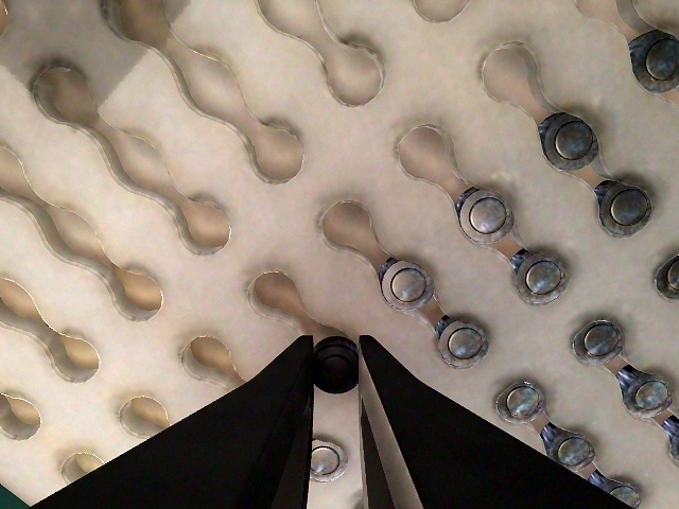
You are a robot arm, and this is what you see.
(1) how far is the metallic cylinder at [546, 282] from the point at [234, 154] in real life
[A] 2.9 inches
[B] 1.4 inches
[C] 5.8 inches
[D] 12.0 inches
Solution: [A]
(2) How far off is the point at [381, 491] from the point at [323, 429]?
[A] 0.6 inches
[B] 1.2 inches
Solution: [B]
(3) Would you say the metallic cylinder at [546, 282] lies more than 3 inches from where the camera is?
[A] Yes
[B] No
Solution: [A]
